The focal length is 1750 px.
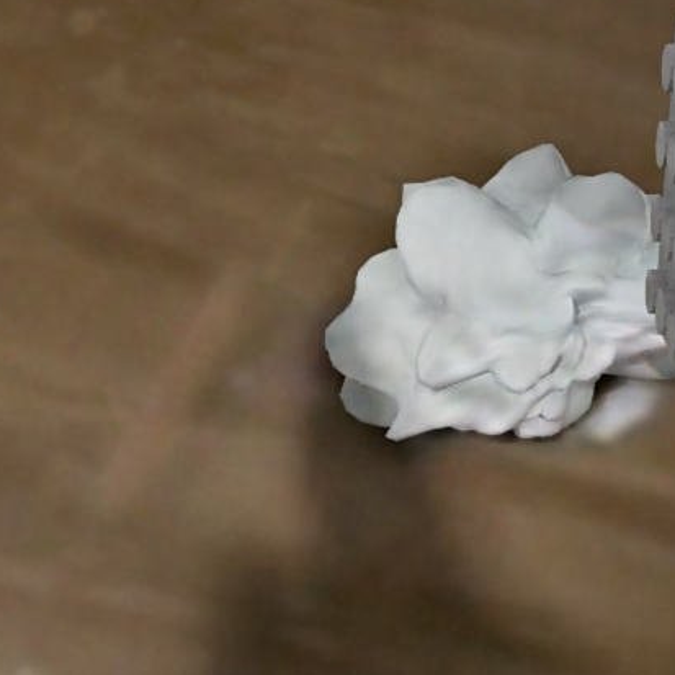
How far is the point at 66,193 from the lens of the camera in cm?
24.9

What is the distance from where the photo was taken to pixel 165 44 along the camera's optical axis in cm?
25.7

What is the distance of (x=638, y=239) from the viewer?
22.3 cm

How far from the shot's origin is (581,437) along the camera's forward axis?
0.239 m

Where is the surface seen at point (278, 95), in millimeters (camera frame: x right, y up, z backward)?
(-9, 35, -254)

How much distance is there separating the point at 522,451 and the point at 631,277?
0.099 feet

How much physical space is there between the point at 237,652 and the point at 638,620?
0.052 metres

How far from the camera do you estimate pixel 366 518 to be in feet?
0.770

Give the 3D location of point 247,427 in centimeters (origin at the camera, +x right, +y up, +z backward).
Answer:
(-1.2, -1.2, -23.8)

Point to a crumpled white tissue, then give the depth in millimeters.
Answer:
(458, 283), 225 millimeters

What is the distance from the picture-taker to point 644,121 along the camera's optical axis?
25.5 cm

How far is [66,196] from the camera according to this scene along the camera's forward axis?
0.248m

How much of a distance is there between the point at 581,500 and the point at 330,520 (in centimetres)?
3.4

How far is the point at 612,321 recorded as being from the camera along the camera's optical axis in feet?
0.728
